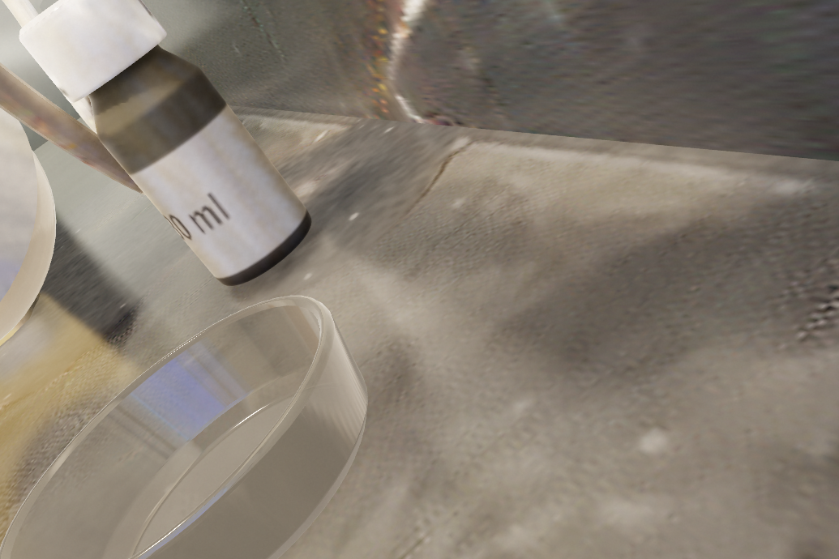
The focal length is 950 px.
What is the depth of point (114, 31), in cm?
20.5
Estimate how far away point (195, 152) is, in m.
0.22
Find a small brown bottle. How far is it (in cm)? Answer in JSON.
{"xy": [193, 173], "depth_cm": 21.8}
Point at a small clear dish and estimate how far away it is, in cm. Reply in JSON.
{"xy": [136, 526], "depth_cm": 15.8}
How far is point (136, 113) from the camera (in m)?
0.21
